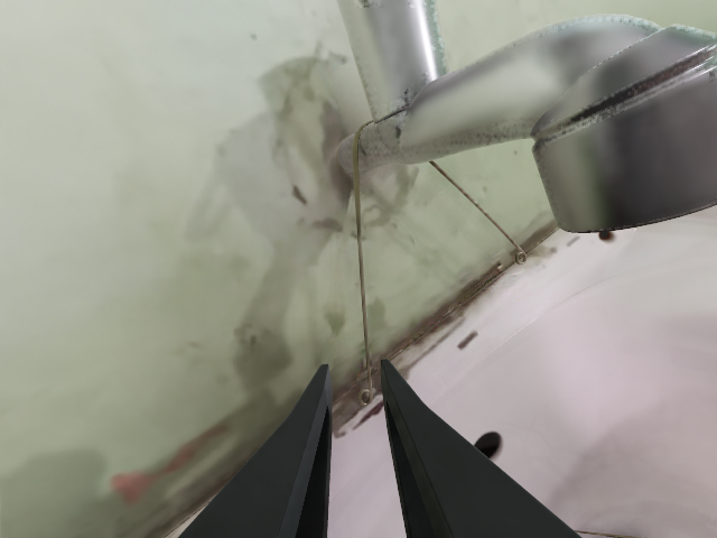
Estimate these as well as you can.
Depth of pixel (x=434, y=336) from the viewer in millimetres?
161
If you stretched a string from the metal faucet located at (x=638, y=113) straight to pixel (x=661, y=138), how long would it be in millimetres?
4
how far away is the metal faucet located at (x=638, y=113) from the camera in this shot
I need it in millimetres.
31
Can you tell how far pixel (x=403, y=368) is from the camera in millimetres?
153
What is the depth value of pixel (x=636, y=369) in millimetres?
155
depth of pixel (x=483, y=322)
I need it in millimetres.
161
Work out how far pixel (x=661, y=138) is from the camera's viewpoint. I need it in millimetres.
31
